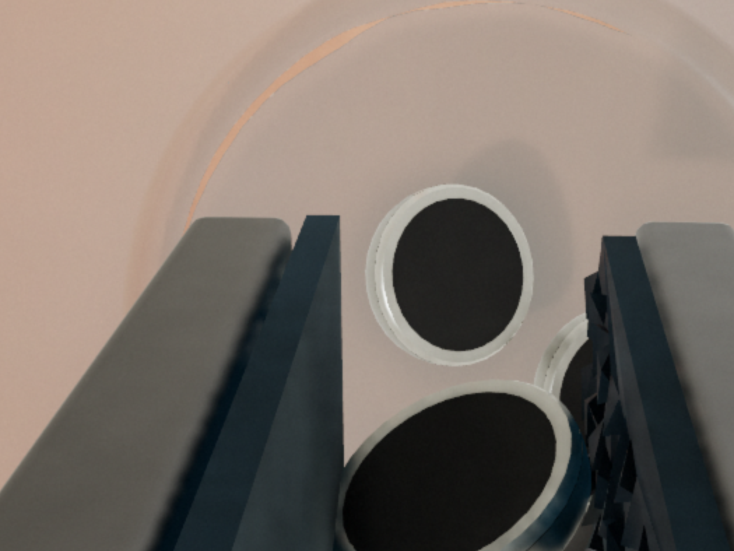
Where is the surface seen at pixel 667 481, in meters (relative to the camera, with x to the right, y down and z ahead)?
(0.012, 0.008, 0.060)

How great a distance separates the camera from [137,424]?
2.56 inches

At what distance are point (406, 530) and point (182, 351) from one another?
0.078ft

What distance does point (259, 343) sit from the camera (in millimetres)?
73

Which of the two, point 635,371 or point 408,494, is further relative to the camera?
point 408,494

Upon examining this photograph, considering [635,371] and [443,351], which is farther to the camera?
[443,351]

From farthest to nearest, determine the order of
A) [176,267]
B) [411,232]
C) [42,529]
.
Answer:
[411,232] > [176,267] > [42,529]

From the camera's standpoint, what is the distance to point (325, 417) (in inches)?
3.37

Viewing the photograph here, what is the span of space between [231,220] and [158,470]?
34mm

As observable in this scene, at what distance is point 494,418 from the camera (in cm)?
9.4

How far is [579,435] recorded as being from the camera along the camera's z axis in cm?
9.0

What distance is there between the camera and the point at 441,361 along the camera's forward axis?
138mm

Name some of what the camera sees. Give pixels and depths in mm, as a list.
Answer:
- round black keycap (471, 471): 92 mm
- pink mat (313, 58): 149 mm

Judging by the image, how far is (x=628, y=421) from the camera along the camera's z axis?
2.74 inches

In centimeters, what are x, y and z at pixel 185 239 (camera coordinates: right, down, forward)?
(-1.0, -0.2, 8.9)

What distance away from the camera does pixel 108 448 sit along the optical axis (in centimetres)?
6.3

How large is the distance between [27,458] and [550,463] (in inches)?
1.40

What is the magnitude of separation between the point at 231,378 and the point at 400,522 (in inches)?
0.91
